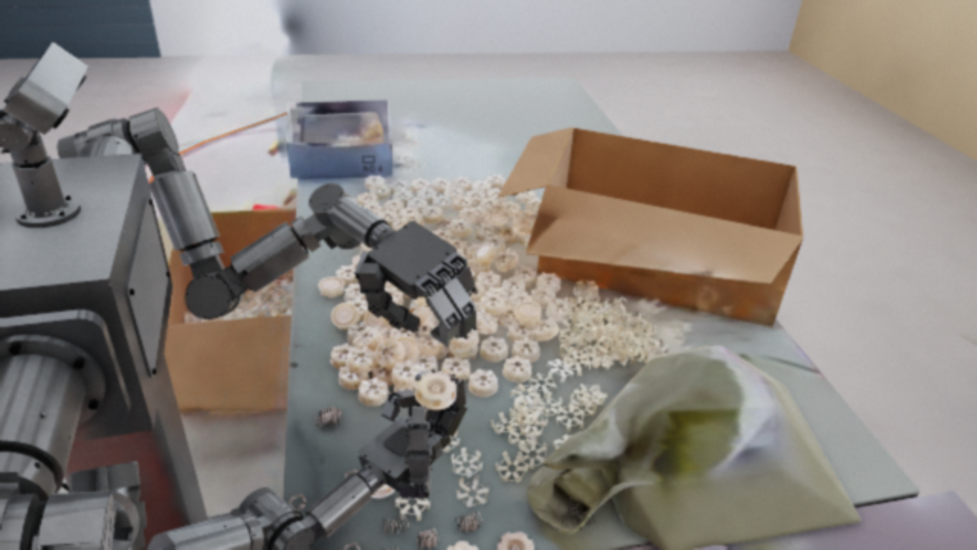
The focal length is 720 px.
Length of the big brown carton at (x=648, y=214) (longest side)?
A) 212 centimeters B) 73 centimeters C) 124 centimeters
B)

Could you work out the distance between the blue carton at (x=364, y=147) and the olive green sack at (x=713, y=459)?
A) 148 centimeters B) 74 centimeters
A)

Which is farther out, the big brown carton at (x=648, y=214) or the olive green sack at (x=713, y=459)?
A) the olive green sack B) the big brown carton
B)

